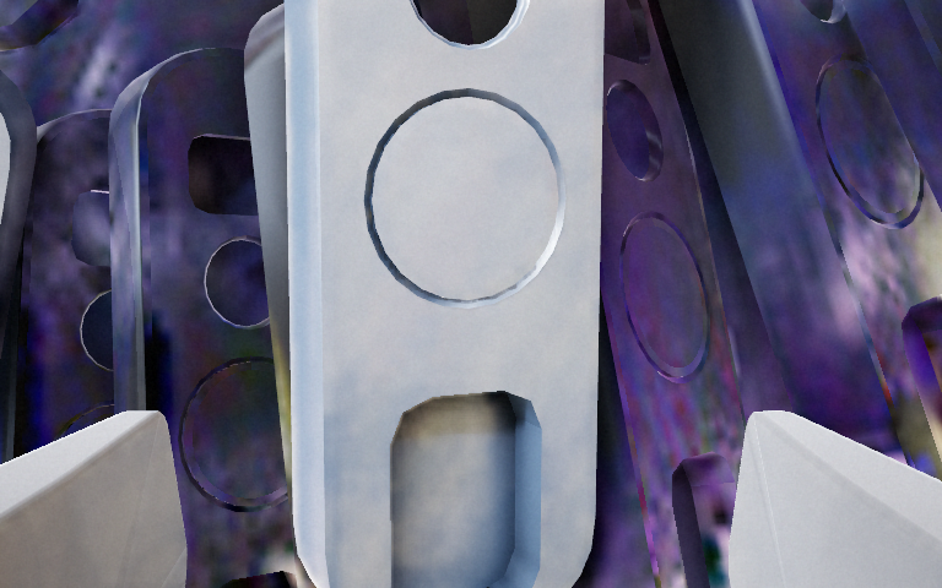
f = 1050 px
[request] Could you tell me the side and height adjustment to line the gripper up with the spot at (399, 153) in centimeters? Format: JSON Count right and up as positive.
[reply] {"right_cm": -0.5, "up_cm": 1.7}
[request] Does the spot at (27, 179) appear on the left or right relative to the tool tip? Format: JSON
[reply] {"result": "left"}
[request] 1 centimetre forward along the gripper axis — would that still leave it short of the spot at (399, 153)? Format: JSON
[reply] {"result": true}
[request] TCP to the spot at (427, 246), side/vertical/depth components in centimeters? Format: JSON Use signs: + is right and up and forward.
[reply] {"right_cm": -0.3, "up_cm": 0.9, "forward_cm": 2.3}
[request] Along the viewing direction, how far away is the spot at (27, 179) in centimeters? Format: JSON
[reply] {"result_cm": 13.1}
